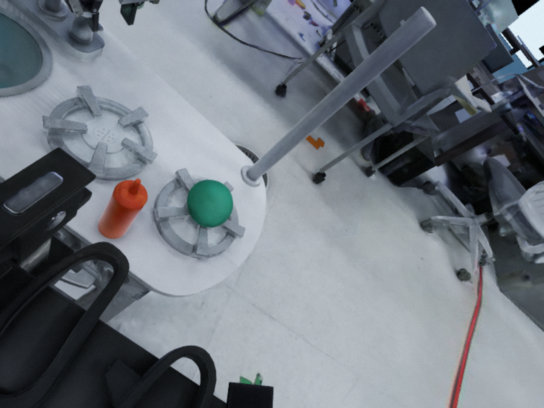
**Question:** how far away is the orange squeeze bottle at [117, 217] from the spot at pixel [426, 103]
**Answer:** ~44.3 inches

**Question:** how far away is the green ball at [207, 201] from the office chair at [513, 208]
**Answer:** ~68.7 inches

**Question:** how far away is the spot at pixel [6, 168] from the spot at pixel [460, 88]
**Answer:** ~49.2 inches

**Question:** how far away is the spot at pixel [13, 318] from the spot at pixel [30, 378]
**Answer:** ~0.9 inches

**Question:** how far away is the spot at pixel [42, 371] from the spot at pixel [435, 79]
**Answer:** ~50.5 inches

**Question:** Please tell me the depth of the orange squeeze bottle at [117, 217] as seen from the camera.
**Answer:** Around 13.7 inches.

